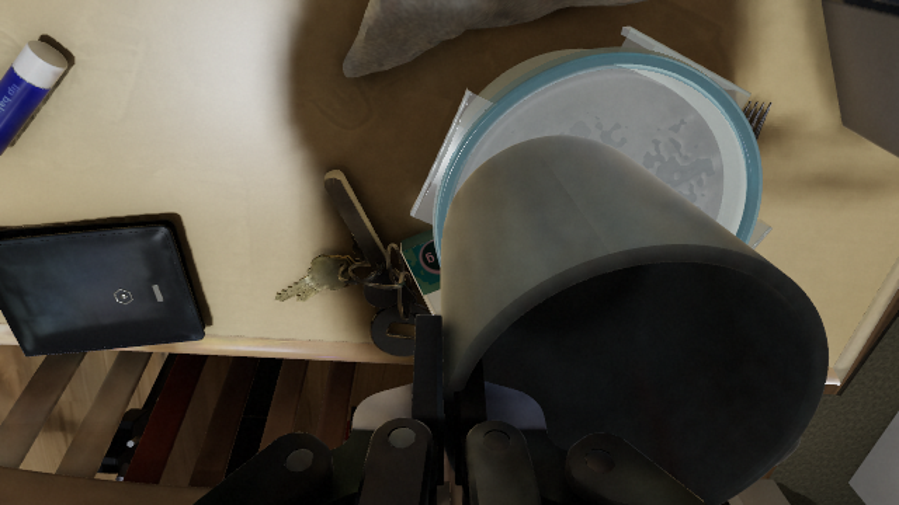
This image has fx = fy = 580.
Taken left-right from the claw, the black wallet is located 23 cm left.
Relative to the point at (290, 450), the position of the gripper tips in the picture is higher.
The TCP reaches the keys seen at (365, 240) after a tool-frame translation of 5 cm left, 7 cm down and 19 cm forward.
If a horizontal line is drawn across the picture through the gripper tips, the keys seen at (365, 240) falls above it.
